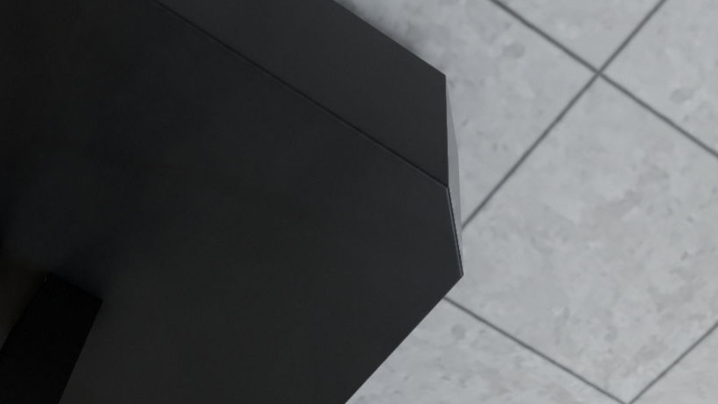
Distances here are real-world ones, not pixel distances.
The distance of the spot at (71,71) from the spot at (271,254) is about 21.5 centimetres.
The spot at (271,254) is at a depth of 88.4 centimetres.
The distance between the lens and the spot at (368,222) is 86.2 centimetres.
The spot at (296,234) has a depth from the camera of 87.3 centimetres.
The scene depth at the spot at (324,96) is 82.5 centimetres.
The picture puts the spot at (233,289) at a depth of 90.5 centimetres.
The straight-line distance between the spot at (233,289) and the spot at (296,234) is 7.9 centimetres.
